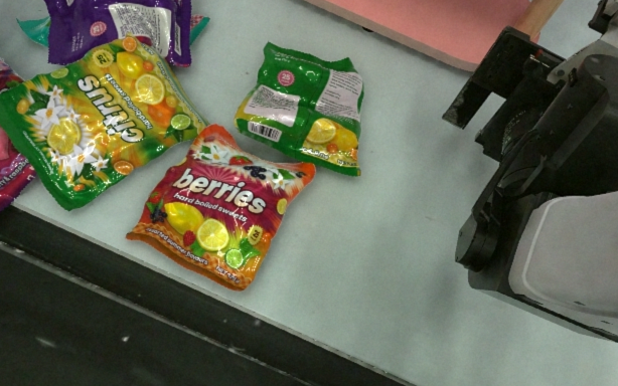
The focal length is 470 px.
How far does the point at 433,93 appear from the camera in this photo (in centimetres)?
57.4

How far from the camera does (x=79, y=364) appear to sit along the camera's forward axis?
0.391 meters

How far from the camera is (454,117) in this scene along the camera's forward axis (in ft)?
1.436

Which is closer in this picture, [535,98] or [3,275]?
[535,98]

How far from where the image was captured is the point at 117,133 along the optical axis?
455mm

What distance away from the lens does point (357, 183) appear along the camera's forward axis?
1.653 ft

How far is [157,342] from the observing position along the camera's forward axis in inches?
16.00

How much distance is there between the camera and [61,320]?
1.328 ft

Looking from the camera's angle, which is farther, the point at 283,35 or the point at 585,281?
the point at 283,35

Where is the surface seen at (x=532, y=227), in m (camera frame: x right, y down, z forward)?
(0.115, 0.018, 0.240)

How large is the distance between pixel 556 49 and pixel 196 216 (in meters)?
0.533

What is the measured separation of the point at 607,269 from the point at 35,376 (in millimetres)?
414

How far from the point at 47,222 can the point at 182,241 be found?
14.7cm

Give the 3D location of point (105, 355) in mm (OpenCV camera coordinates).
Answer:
(-173, 138, 397)

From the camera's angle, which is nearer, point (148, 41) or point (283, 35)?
point (148, 41)

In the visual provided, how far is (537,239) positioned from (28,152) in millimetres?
430

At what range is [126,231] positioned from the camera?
448mm

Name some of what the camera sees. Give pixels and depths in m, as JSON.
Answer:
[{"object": "green yellow candy bag", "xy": [302, 124], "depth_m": 0.472}]
